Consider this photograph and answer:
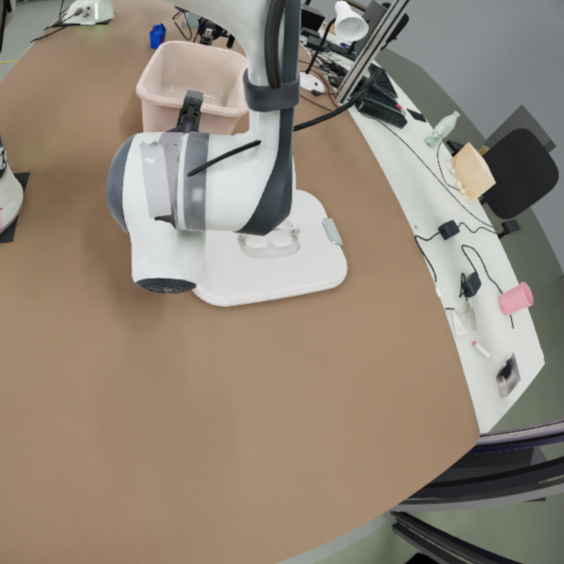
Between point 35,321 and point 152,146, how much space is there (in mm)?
344

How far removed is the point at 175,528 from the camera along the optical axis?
12.10 inches

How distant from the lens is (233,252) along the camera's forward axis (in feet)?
1.68

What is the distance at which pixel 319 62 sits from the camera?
3.660 feet

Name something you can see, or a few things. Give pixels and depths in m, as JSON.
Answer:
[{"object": "pink cup", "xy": [524, 297], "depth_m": 0.758}, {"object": "water bottle", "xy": [433, 138], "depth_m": 1.116}]

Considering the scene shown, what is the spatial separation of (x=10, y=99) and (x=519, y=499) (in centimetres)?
169.1

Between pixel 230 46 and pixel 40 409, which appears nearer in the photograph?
pixel 40 409

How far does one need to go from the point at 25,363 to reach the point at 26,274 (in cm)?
14.6

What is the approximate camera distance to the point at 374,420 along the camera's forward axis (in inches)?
19.65

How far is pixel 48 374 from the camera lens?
1.074 ft

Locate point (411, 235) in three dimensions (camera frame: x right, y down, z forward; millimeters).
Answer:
(358, -124, 770)

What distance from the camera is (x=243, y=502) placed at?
0.36 metres

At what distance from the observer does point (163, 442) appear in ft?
1.18

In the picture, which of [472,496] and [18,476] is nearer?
[18,476]

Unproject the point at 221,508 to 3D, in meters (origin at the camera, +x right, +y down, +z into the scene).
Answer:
(-0.086, 0.333, 0.346)

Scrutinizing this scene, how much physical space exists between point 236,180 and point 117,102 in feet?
2.04

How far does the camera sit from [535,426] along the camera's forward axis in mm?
448

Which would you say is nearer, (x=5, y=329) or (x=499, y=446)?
(x=5, y=329)
